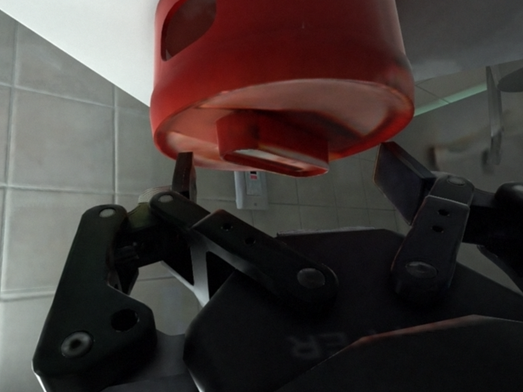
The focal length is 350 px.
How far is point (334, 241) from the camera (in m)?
0.097
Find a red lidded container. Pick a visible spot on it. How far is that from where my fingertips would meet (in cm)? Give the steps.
Where the fingertips would meet: pixel (281, 155), depth ≈ 17.4 cm
Red lidded container: pixel (292, 92), depth ≈ 12.8 cm
Ahead = object depth − fingertip depth = 12.8 − 17.4 = -4.6 cm
Right of the fingertips ≈ -0.2 cm
Down from the fingertips ≈ -1.9 cm
Distance = √(ahead² + right² + down²) = √((-4.6)² + (-0.2)² + (-1.9)²) = 5.0 cm
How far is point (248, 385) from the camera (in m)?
0.063
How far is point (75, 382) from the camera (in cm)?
6.5
